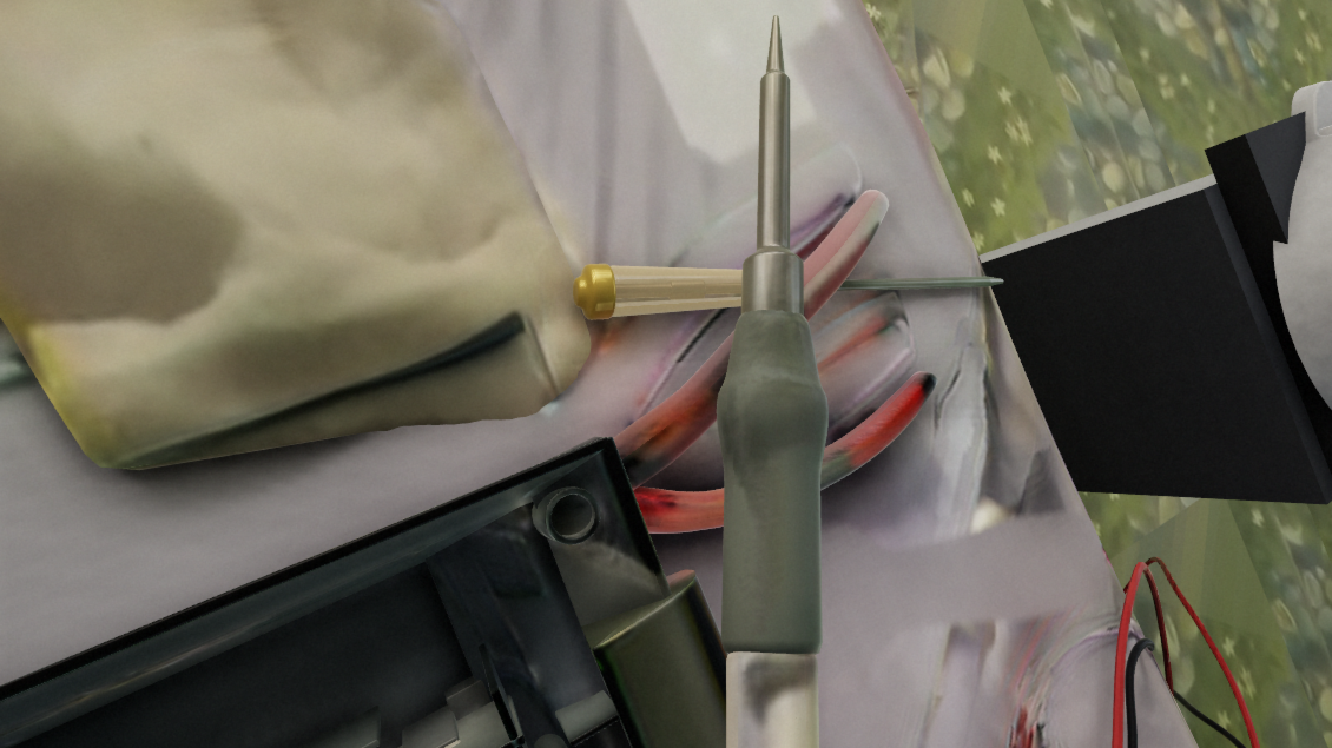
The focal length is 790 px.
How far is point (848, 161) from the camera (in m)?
0.255
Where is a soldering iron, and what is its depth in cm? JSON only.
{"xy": [779, 696], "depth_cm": 11.1}
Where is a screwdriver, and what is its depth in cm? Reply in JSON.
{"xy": [600, 284], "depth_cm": 20.1}
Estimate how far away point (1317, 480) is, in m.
0.325
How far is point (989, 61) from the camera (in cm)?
107.8
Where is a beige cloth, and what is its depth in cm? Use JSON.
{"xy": [198, 303], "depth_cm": 16.0}
